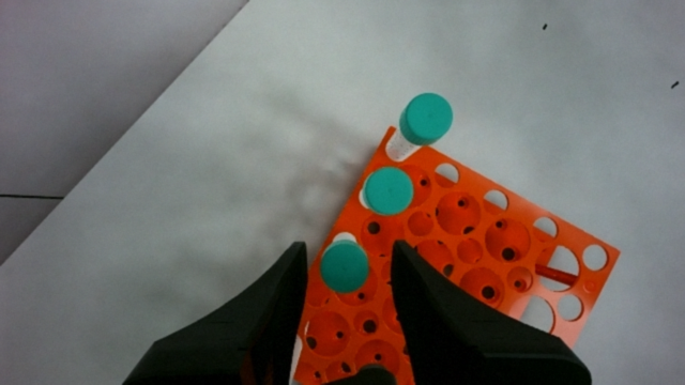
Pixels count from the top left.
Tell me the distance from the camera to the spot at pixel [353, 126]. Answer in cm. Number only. 22.8
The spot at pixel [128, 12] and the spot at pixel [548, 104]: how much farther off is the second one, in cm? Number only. 4.1
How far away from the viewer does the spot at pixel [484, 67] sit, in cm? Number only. 23.0
